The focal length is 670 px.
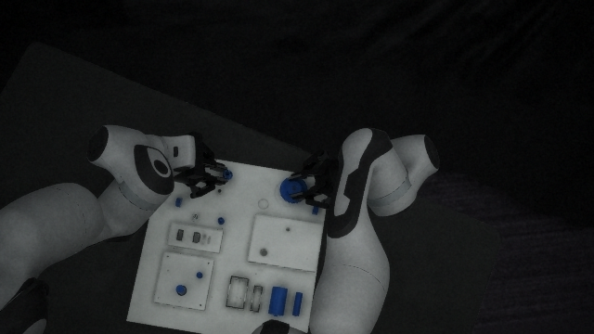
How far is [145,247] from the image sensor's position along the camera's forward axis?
147.3 centimetres

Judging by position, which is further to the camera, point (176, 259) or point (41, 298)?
point (176, 259)

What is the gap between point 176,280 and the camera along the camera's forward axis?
1.448 meters

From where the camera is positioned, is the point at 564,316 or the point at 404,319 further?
the point at 564,316

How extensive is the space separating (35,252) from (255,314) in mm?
628

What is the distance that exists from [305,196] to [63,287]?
0.556 meters

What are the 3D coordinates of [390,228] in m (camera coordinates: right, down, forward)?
(0.210, 0.139, 1.518)

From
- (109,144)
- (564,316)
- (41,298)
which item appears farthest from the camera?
(564,316)

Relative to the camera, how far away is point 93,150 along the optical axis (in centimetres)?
123.1

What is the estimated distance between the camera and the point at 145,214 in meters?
1.239

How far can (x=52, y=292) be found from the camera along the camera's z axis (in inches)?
56.84

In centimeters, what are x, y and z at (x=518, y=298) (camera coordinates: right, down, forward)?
(73.4, 43.6, 223.5)

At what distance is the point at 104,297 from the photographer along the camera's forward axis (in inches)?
56.95

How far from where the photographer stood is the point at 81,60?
5.223ft

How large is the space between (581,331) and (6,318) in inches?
75.28

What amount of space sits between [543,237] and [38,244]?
1830 mm

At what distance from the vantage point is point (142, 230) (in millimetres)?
1490
